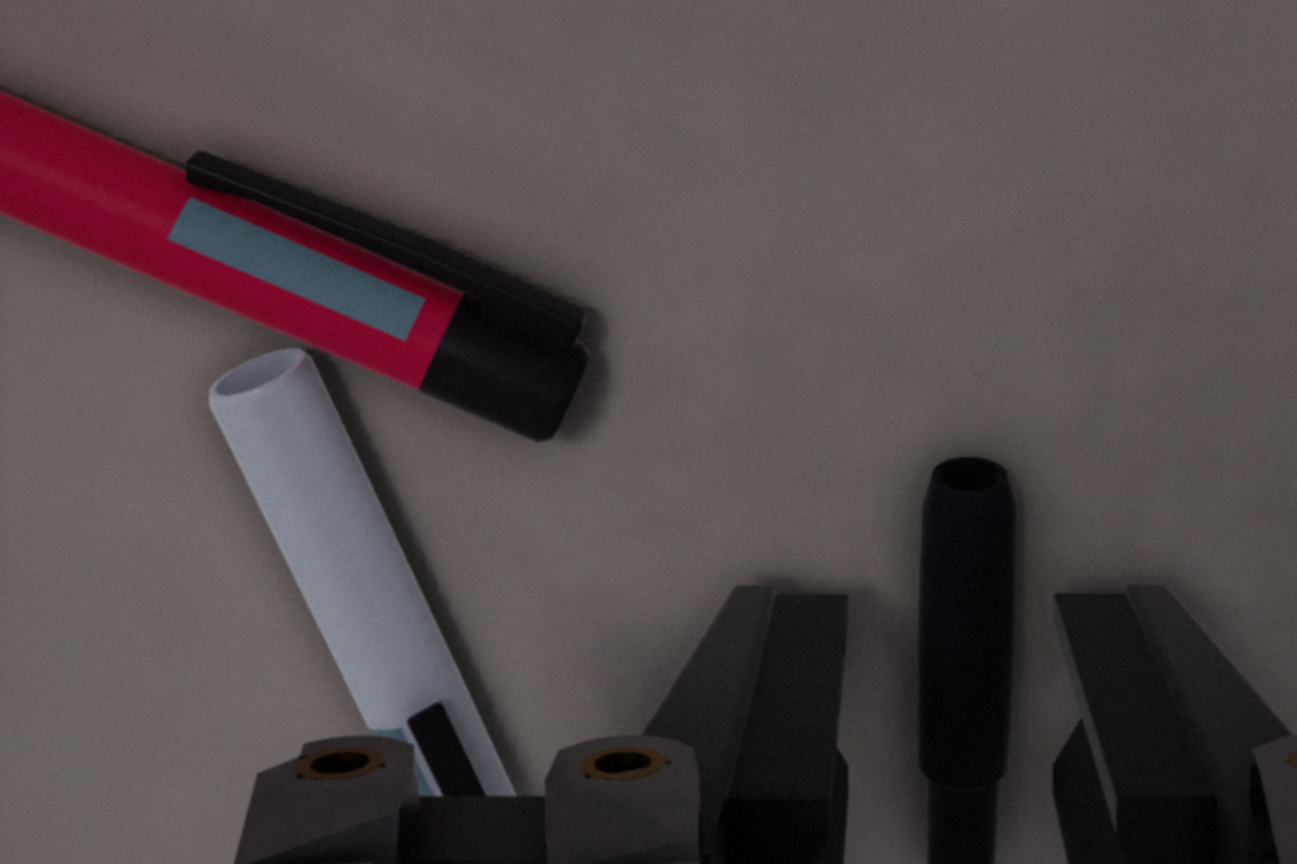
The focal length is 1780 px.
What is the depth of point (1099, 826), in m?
0.16
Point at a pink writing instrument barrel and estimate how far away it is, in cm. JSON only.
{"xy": [282, 285], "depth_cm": 17.1}
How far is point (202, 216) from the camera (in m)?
0.17
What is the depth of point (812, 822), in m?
0.13
